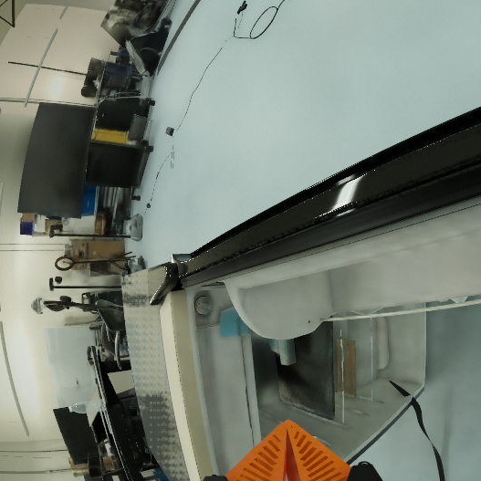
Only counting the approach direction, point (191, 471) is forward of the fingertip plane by 19.8 centimeters.
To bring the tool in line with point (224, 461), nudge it left.
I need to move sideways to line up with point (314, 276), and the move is 4.8 centimeters right.
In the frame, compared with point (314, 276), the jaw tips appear lower.
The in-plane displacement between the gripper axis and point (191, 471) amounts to 11.7 centimeters left and 22.3 centimeters down.
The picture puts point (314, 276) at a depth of 32.3 centimeters.
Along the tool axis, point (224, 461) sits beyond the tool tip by 28.4 centimeters.
